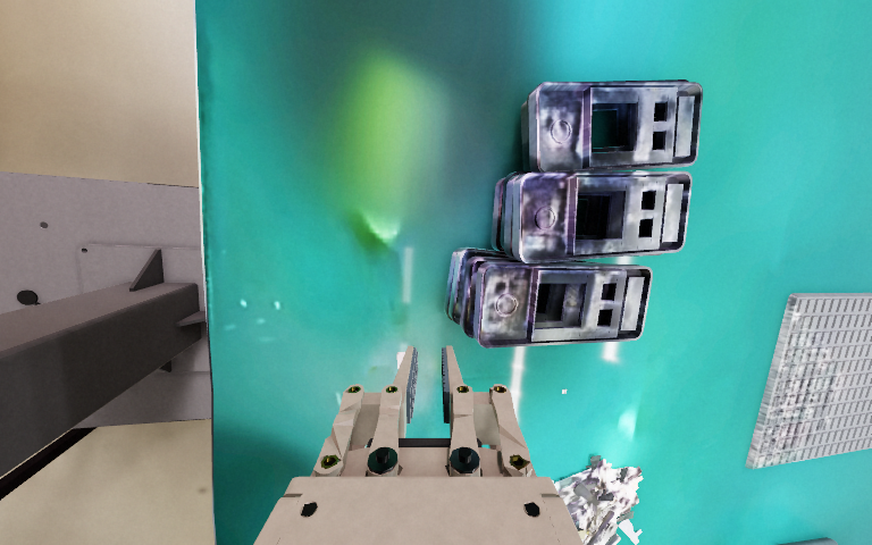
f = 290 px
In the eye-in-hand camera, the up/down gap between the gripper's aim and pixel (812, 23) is eleven inches up.
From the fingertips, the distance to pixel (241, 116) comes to eight inches.
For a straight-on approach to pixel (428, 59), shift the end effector zero inches to the left and eight inches up.
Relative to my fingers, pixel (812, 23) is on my right.
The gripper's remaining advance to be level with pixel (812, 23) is four inches.
